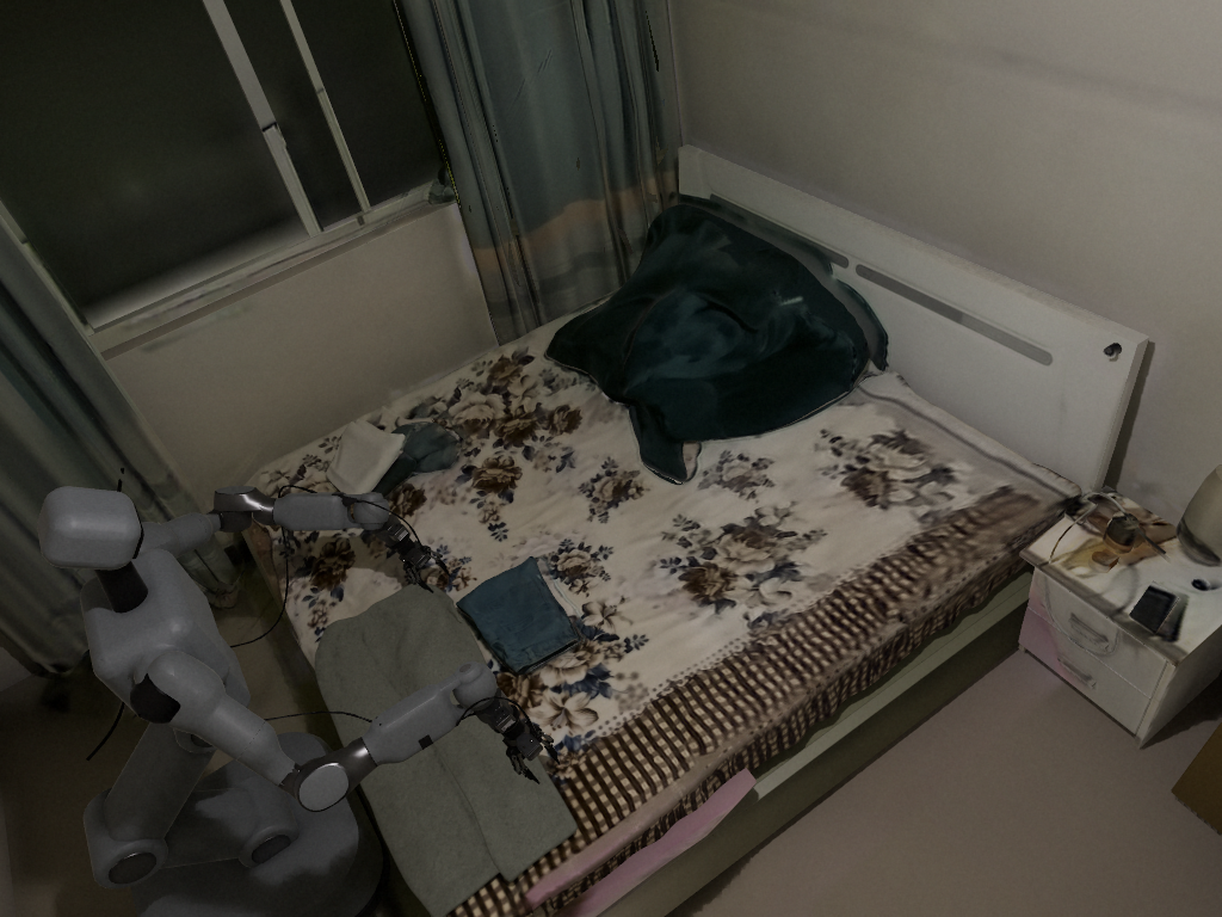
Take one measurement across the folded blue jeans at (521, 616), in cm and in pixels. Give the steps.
Actual span ≈ 22.6 cm
Edges: (484, 639), (554, 597)
Apparent span = √((554 - 484)² + (639 - 597)²) = 82 px
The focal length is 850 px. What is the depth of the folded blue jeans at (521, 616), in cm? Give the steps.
Distance = focal length × actual span / apparent span = 850 × 22.6 / 82 = 234.3 cm
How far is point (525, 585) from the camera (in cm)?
240.3
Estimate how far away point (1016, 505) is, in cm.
242.6
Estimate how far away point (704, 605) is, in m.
2.307
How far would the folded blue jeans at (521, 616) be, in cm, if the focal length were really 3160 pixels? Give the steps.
Distance = focal length × actual span / apparent span = 3160 × 22.6 / 82 = 870.9 cm
